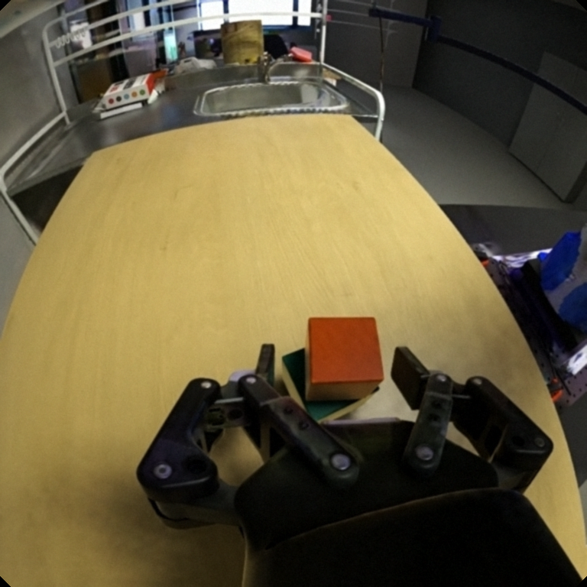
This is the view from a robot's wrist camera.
Operator: Is point (117, 225) higher or lower than the gripper's aim point in the wrist camera, and by what distance? Use millimeters. Answer in JSON. Positive means up.
Robot: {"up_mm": 88}
Operator: how far is point (530, 358) away from the gripper tips
Use millimeters. Answer in JSON.
Robot: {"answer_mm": 254}
Operator: Compute the lateral displacement of point (117, 225) from the center of the fingertips. Use millimeters. Answer in JSON. Count right as positive.
Robot: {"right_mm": -275}
Operator: How much should the hand move in the plane at right angles to the fingers to point right at point (513, 267)? Use millimeters. Answer in JSON. Count right and up as positive.
Robot: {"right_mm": 357, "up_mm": 27}
Operator: how much further does the gripper need to advance to be level with point (117, 225)
Use millimeters. Answer in JSON.
Robot: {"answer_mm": 197}
